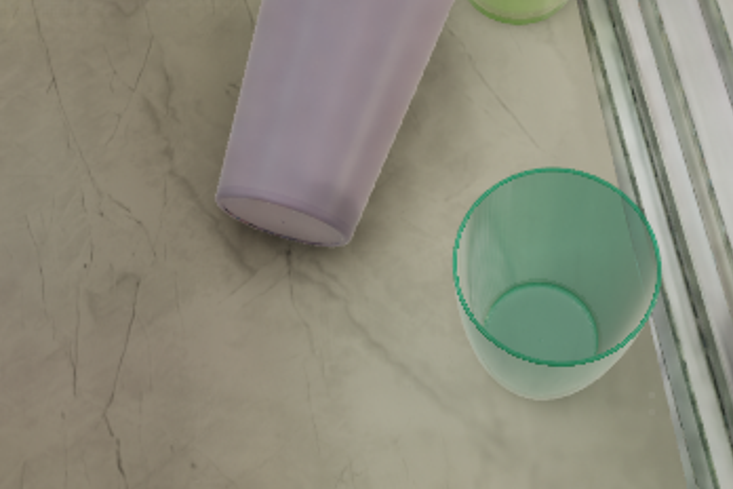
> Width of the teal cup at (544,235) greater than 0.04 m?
Yes
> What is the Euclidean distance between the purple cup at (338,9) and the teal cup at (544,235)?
0.129 m
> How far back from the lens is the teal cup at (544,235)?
0.531 m
